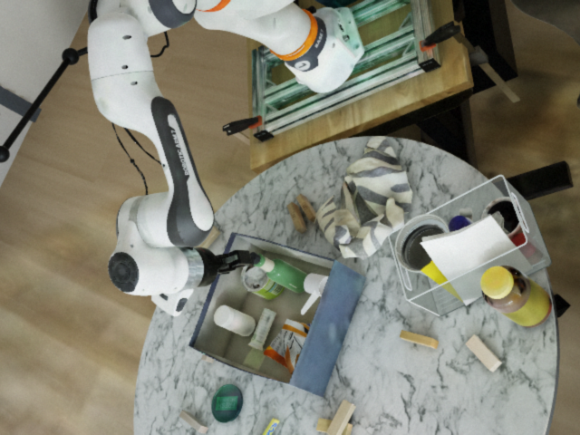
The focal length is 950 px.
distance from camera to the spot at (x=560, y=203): 2.6 metres
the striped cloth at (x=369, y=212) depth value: 2.0 metres
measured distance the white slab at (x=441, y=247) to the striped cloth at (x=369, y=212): 0.4 metres
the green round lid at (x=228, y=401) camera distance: 2.1 metres
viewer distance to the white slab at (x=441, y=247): 1.7 metres
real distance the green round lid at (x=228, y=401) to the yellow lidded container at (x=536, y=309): 0.7 metres
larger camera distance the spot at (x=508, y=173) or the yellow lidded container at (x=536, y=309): The spot at (x=508, y=173)
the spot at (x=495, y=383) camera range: 1.7 metres
